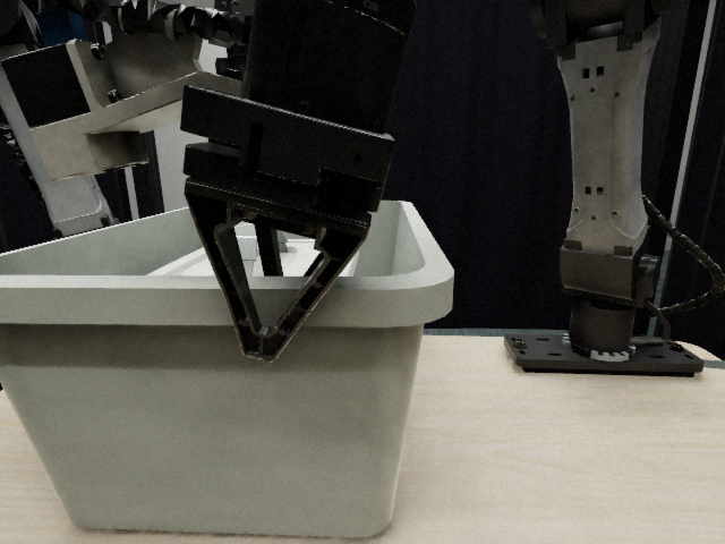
> Find the depth of the surface at (416,312).
approximately 19.1 centimetres
> Please report the distance between the lens and the surface at (387,305).
approximately 18.7 centimetres
> please estimate depth for the surface at (681,365)
approximately 44.8 centimetres
> Can you tell me whether the surface at (420,39) or the surface at (520,448) is closer to the camera?
the surface at (520,448)
> Which would the camera see as farther away: the surface at (691,541) or the surface at (317,224)?
the surface at (691,541)
